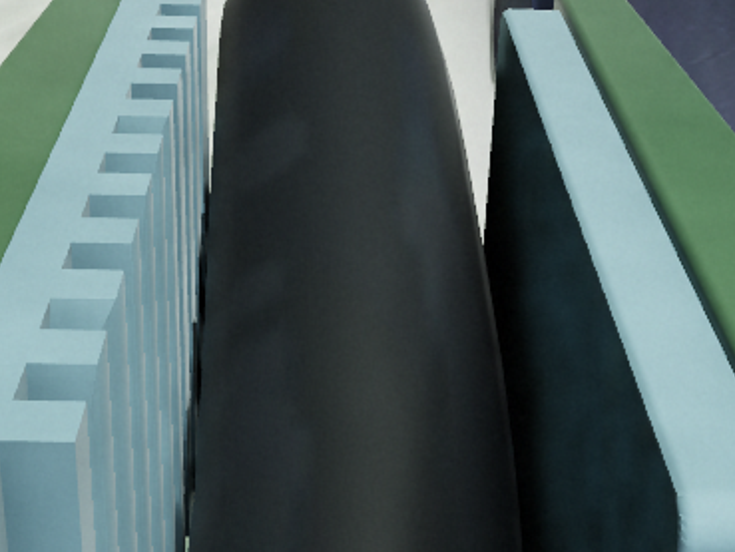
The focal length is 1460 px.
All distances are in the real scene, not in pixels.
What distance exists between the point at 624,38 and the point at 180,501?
0.100ft

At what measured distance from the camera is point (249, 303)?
0.067 metres

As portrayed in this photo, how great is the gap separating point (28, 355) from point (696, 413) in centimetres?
1.9

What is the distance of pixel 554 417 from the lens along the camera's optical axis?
0.057 m

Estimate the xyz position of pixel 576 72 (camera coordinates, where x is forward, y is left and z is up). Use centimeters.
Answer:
(6.8, -1.0, 0.9)

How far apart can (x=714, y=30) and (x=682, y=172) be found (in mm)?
106

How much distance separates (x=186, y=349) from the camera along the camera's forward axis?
70 millimetres

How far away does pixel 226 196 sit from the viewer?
0.074m

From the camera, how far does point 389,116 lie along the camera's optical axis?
0.073m

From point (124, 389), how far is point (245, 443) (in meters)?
0.016

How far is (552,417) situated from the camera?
5.8cm

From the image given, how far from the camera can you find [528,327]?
0.065 meters

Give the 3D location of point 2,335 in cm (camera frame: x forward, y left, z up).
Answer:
(4.3, 1.1, -0.2)

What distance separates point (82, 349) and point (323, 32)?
0.124 feet

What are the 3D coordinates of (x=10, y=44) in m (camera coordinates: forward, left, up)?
(0.170, 0.042, 0.027)

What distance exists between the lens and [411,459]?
0.197ft

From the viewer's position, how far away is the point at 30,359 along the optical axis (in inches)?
1.63

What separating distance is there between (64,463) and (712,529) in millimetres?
17
